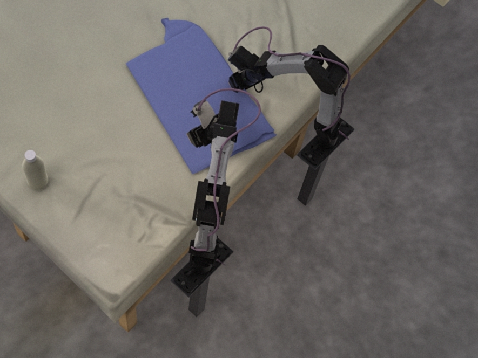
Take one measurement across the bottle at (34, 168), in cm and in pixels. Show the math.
Physical size ≈ 6.7 cm
Edge pixels: (24, 172), (44, 166)
Size in pixels = √((44 - 24)² + (172 - 166)²) = 21 px
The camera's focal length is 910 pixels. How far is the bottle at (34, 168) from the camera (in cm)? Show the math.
Distance = focal length × physical size / size in pixels = 910 × 6.7 / 21 = 290.3 cm
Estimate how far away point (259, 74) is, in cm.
286.6
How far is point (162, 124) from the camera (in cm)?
307.8
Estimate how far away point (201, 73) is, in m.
3.15
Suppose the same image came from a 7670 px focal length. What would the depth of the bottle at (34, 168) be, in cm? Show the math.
Distance = focal length × physical size / size in pixels = 7670 × 6.7 / 21 = 2447.1 cm
